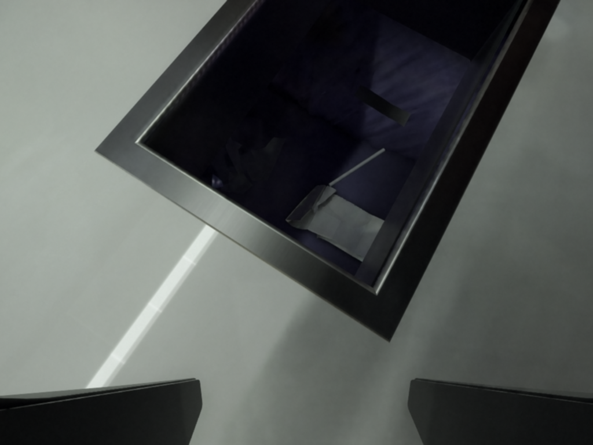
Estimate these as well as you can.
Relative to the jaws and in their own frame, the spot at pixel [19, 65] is 16.9 centimeters to the left, 12.6 centimeters up and 11.0 centimeters forward.
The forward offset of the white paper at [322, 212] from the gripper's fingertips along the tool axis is 42.2 centimeters.
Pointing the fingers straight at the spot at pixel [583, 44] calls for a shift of 18.8 centimeters to the right and 14.5 centimeters up.
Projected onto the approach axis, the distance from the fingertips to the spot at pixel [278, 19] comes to 17.7 centimeters.
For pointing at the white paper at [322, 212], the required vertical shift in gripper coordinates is down.
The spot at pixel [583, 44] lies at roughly 18.6 centimeters from the camera.
